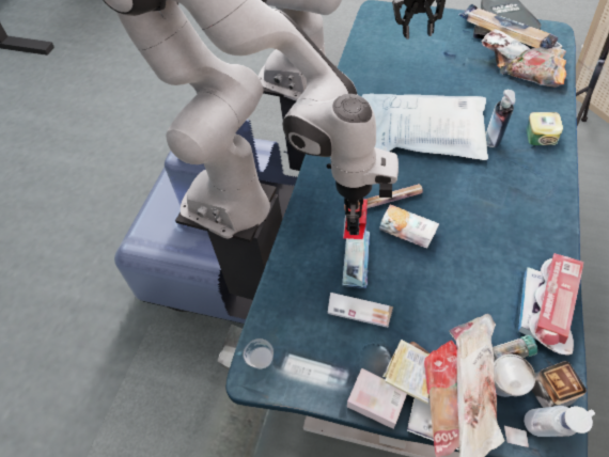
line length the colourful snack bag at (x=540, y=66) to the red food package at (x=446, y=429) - 1.10 metres
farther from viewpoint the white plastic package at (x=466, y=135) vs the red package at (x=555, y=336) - The white plastic package
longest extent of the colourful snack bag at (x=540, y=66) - 0.19 metres
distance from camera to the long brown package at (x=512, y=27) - 1.84 metres
